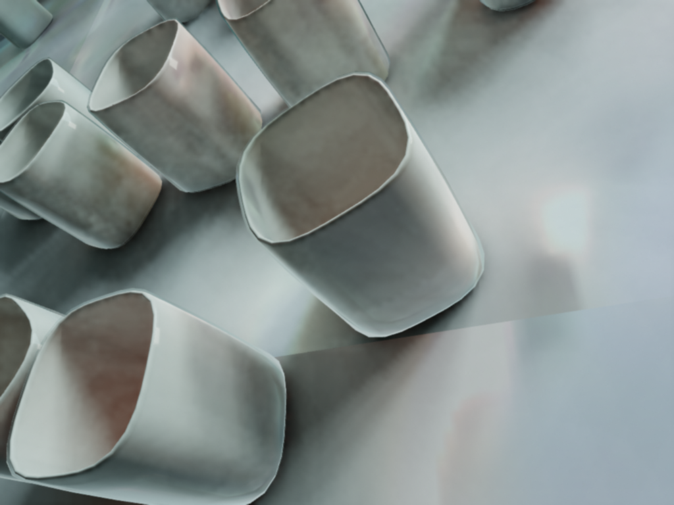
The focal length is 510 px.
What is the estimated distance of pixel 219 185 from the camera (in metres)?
0.36

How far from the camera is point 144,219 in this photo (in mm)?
391

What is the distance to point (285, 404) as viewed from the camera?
0.25 meters

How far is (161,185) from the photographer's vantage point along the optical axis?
1.325 feet

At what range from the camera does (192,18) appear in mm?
536

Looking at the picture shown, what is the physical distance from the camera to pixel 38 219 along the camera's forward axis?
48.0 centimetres

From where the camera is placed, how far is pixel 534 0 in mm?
301

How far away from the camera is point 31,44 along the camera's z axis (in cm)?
79.8

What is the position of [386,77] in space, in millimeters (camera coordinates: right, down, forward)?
(32, -115, 333)

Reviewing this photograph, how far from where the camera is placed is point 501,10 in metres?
0.31
